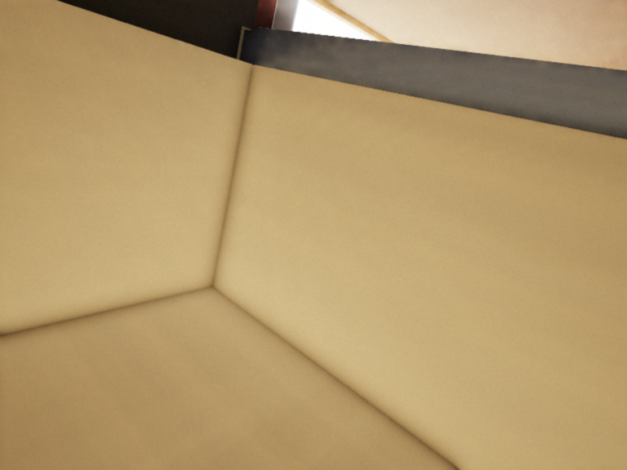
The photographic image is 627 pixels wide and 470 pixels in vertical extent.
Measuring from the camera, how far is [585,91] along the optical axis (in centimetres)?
22.4

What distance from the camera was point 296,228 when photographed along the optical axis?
357 mm

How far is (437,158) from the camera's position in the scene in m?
0.27

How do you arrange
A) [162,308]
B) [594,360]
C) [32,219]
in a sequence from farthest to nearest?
[162,308]
[32,219]
[594,360]

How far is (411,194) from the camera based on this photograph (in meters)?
0.28

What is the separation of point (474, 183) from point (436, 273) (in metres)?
0.07

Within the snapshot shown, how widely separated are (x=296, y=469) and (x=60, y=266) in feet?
0.76

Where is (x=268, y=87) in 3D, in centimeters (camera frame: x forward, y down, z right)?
(36.3, -13.6, -4.2)

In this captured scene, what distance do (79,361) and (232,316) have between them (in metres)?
0.14

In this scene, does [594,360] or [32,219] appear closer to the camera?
[594,360]

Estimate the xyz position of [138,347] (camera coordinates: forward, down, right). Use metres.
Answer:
(0.320, 0.091, -0.142)

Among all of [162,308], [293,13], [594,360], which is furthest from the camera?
[293,13]

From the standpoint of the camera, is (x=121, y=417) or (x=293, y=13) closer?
(x=121, y=417)

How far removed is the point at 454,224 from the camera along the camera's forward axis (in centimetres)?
26.8

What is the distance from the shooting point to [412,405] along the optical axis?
0.30m

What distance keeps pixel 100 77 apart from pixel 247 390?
0.25 meters

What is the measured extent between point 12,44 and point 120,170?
0.10 meters

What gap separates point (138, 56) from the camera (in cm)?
29.4

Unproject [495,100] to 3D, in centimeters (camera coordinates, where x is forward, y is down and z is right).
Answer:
(25.4, -8.6, 11.7)

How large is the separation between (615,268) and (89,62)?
0.35 m

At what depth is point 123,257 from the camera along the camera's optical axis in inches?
13.69

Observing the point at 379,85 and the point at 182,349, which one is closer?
the point at 379,85

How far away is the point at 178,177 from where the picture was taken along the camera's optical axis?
1.177ft
